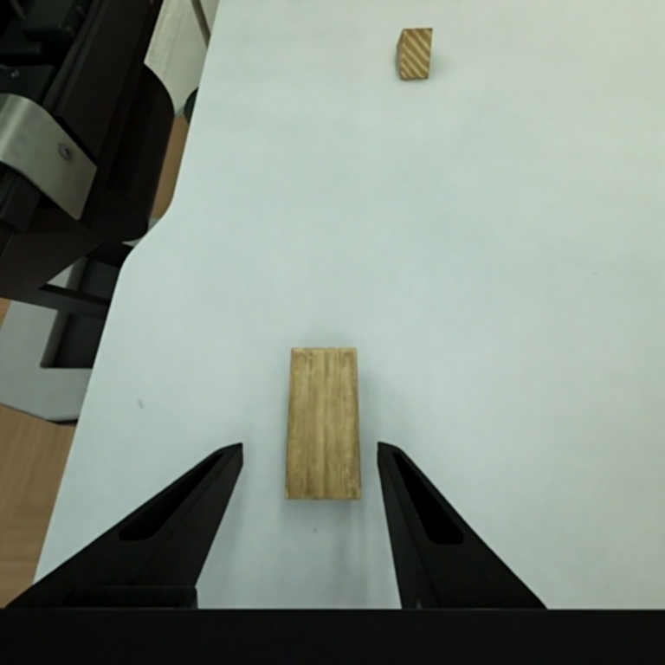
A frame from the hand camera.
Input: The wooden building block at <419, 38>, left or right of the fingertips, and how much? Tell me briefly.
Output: Best guess: 0.080 m right.
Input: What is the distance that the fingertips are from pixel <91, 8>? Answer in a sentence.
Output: I'd put it at 0.407 m.
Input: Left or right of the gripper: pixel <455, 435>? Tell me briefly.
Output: Right!
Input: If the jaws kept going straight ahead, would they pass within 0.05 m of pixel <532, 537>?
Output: No.
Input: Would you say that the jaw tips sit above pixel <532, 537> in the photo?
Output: Yes.
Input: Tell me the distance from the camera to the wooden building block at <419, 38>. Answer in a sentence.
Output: It's about 0.255 m away.
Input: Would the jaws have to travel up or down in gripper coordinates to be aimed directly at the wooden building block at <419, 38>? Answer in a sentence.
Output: The gripper should go up.
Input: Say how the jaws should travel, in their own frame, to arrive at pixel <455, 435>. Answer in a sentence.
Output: Move the gripper 0.074 m right, 0.015 m down and 0.048 m forward.
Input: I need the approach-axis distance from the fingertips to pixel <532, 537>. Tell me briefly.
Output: About 0.026 m, forward only.
